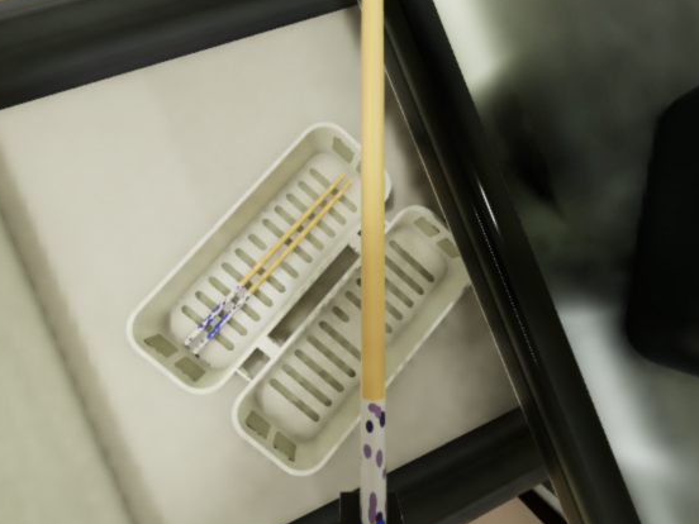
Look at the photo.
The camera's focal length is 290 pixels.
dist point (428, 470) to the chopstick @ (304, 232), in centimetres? roughly 27.6 centimetres
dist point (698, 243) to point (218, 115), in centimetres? roughly 36.3 centimetres
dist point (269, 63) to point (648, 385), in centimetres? roughly 39.5 centimetres
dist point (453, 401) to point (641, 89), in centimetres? roughly 29.4 centimetres
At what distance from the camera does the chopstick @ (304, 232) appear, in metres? roughly 0.300 metres
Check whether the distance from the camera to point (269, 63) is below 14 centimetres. no
